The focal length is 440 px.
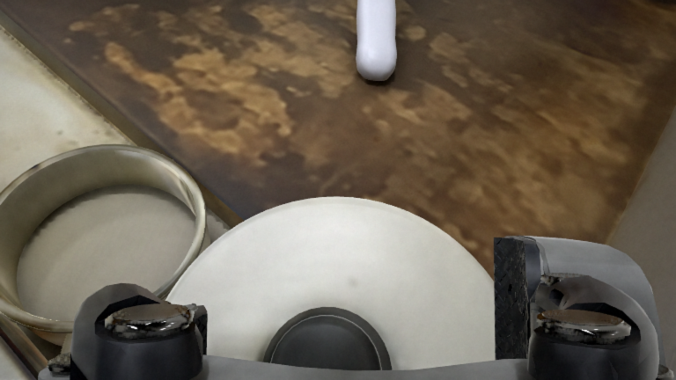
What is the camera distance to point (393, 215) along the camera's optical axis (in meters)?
0.18

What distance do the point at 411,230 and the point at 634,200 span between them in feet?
0.62

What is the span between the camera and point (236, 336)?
0.543 ft

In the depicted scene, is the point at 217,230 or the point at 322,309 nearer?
the point at 322,309

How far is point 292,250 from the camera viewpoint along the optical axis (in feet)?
0.59

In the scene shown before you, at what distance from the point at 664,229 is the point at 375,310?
0.509ft

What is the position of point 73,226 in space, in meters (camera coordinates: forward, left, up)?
(0.250, 0.151, -0.021)

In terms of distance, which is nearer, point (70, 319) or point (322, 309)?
point (322, 309)

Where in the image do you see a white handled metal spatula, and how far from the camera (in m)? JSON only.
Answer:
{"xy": [379, 20], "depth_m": 0.316}

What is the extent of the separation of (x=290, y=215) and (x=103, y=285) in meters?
0.12

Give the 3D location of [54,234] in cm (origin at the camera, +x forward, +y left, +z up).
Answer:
(24.6, 15.9, -2.5)

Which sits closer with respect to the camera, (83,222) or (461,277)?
(461,277)

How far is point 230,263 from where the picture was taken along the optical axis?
0.18 metres

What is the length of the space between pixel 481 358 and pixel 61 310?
20.5 centimetres

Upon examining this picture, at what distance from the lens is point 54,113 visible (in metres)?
0.29

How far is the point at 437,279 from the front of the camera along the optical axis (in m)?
0.17

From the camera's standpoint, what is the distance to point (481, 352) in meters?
0.16

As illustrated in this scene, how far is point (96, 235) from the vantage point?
24.9 centimetres
